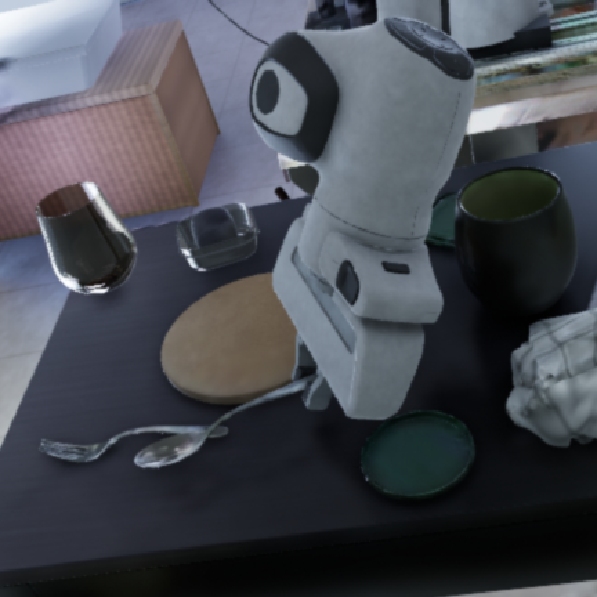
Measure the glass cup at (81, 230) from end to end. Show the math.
Physical span: about 12.2 cm
Endpoints: (60, 188), (111, 290)
Span in the image = sqrt((111 - 60)^2 + (290 - 188)^2) = 114 px
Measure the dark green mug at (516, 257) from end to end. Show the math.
Physical span: about 13.1 cm
Endpoints: (516, 165), (516, 316)
Span in the image = 316 - 165 = 151 px
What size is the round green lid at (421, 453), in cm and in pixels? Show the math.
Physical span: about 8.8 cm
Endpoints: (363, 473), (472, 437)
Span in the image = sqrt((472 - 363)^2 + (473 - 437)^2) = 115 px
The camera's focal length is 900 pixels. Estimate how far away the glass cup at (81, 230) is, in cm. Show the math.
Depth = focal length * physical span / span in the image = 900 * 12.2 / 114 = 96.3 cm
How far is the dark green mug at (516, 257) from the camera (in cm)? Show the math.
Depth = focal length * physical span / span in the image = 900 * 13.1 / 151 = 78.1 cm
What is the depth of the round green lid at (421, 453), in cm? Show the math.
Depth = focal length * physical span / span in the image = 900 * 8.8 / 115 = 68.9 cm
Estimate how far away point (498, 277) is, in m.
0.75
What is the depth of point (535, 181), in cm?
78.2
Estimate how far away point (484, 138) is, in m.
1.19
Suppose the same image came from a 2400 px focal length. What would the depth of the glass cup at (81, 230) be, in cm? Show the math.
Depth = focal length * physical span / span in the image = 2400 * 12.2 / 114 = 256.8 cm
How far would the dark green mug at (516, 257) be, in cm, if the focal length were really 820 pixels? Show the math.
Depth = focal length * physical span / span in the image = 820 * 13.1 / 151 = 71.1 cm
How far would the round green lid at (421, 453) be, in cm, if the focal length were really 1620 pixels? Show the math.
Depth = focal length * physical span / span in the image = 1620 * 8.8 / 115 = 124.0 cm
